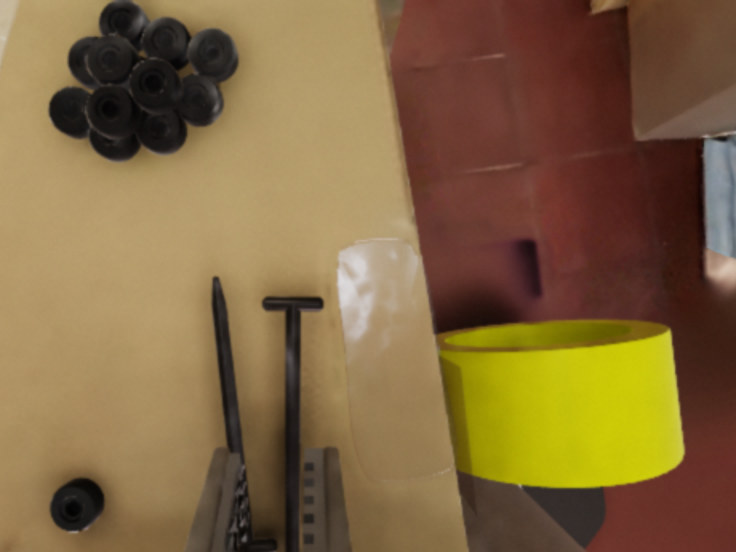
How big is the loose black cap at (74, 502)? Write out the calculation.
Real span ≈ 1.5 cm
Edge pixels: (60, 488), (94, 521)
Span in the image = √((94 - 60)² + (521 - 488)²) = 47 px
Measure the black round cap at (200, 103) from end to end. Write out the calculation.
Real span ≈ 1.6 cm
Edge pixels: (200, 73), (200, 126)
Span in the image = 126 - 73 = 53 px
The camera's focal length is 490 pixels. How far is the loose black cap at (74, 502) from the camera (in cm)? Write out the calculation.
Distance from the camera = focal length × real span / span in the image = 490 × 1.5 / 47 = 15.6 cm
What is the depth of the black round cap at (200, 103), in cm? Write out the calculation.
Distance from the camera = focal length × real span / span in the image = 490 × 1.6 / 53 = 14.8 cm
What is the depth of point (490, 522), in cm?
77.5
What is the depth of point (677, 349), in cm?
108.1
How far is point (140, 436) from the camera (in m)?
0.16
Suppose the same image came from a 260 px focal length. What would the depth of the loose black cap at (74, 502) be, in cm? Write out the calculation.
Distance from the camera = focal length × real span / span in the image = 260 × 1.5 / 47 = 8.3 cm
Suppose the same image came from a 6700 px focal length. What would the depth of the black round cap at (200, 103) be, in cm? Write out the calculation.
Distance from the camera = focal length × real span / span in the image = 6700 × 1.6 / 53 = 202.3 cm
